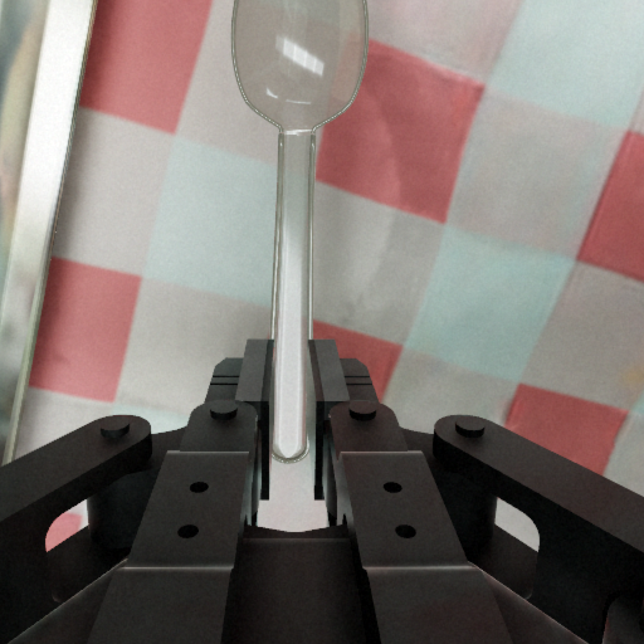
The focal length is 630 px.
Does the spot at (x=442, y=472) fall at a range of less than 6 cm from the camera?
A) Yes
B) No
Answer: B) No
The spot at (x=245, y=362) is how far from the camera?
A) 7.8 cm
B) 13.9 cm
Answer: B) 13.9 cm
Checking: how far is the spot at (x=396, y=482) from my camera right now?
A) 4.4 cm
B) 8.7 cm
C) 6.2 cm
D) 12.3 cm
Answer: B) 8.7 cm
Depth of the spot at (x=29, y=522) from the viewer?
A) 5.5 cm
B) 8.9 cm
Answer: B) 8.9 cm
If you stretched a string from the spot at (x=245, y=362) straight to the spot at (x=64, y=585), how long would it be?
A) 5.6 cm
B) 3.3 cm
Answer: A) 5.6 cm
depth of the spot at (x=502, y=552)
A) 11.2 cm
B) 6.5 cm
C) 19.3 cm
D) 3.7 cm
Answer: A) 11.2 cm
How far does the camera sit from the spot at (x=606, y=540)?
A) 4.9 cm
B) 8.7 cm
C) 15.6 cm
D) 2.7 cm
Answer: B) 8.7 cm
